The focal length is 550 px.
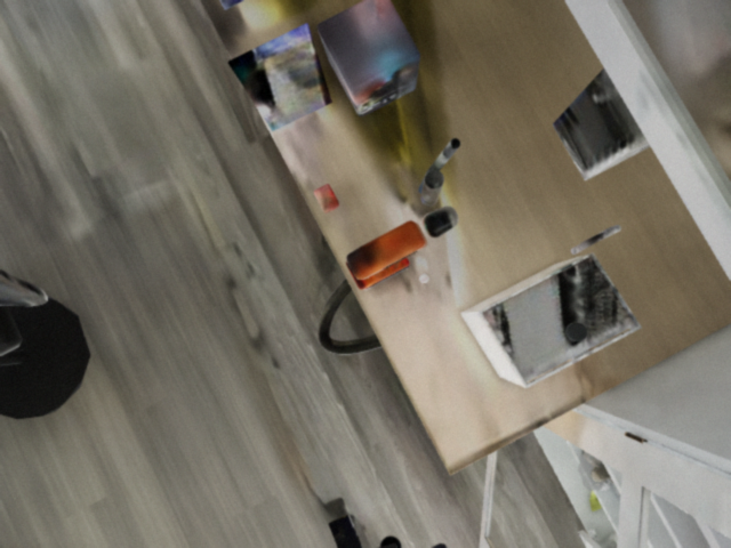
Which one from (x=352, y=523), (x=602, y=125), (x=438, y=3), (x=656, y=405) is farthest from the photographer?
(x=352, y=523)

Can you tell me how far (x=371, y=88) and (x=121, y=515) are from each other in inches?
70.85

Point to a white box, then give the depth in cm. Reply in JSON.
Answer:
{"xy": [546, 331], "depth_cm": 93.8}

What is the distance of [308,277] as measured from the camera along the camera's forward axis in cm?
206.7

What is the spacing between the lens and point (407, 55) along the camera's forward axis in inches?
40.29

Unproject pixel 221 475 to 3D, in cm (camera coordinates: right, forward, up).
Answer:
(-52.9, 200.7, -73.8)

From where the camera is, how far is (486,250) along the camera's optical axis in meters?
1.140

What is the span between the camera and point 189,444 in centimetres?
201.7

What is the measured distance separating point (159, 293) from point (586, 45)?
163.7cm

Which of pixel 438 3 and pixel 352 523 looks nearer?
pixel 438 3

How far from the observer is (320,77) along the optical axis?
1.164m

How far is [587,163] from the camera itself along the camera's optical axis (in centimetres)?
94.8

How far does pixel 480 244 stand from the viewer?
1.141 meters

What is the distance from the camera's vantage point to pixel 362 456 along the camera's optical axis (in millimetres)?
2009

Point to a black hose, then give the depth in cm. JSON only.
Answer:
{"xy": [350, 345], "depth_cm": 190.1}

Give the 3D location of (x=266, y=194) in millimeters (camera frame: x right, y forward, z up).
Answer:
(-378, 2096, 304)

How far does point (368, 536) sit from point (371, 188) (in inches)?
55.18

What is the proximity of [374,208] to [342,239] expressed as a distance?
93mm

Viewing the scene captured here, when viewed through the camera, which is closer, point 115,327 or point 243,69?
point 243,69
